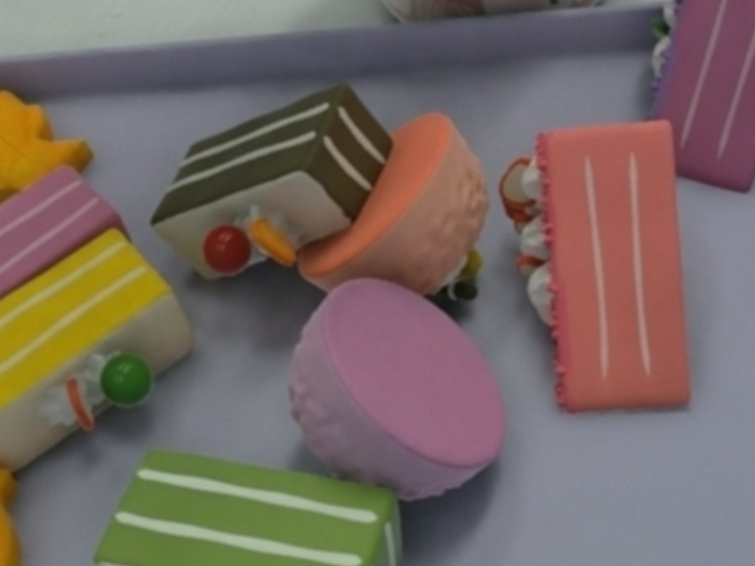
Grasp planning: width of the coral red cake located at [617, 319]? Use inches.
1.8 in
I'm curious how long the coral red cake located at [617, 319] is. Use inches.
2.9 in
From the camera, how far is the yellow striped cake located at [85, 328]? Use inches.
13.0 in
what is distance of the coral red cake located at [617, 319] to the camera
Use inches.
12.5 in
